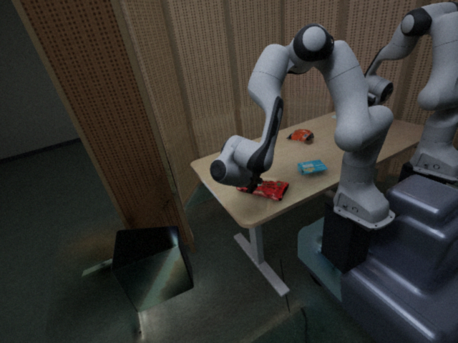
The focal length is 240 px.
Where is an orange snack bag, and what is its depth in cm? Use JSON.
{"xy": [295, 135], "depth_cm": 153.2}
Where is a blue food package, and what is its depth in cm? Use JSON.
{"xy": [308, 167], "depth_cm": 118.4}
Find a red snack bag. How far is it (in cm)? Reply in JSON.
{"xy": [272, 189], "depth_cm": 107.8}
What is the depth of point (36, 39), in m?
1.079
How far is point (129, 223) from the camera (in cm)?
167.1
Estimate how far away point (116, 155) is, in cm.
139.2
